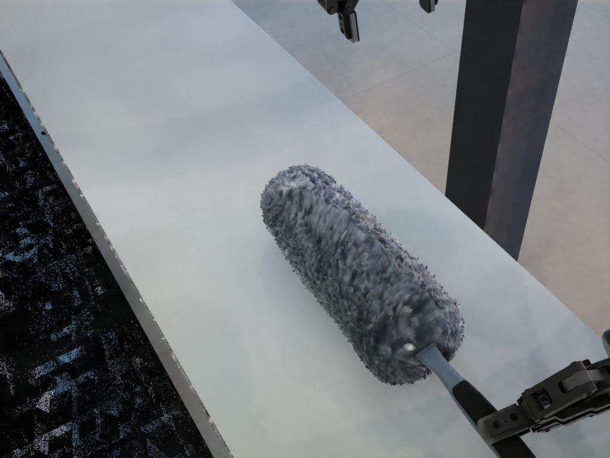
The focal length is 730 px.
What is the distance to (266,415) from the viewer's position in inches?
29.29

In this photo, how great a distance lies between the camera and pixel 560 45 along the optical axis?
4.490ft

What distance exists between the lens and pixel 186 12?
129.7 centimetres

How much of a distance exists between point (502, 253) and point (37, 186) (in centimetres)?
66.4

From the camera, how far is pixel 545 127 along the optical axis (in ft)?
5.00

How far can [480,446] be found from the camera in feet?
2.32

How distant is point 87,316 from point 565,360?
559 millimetres

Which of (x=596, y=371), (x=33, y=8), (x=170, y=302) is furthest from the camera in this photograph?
(x=33, y=8)

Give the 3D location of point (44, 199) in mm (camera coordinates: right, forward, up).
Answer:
(-374, 1044, 42)

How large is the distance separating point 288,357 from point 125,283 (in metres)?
1.32

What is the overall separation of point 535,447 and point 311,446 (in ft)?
0.71

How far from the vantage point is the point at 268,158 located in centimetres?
101.5

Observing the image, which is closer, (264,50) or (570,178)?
(264,50)

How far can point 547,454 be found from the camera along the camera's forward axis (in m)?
0.70

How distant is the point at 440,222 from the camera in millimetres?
912

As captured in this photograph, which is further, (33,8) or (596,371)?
(33,8)

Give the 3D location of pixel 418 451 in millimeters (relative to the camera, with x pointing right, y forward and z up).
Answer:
(111, 707, -217)
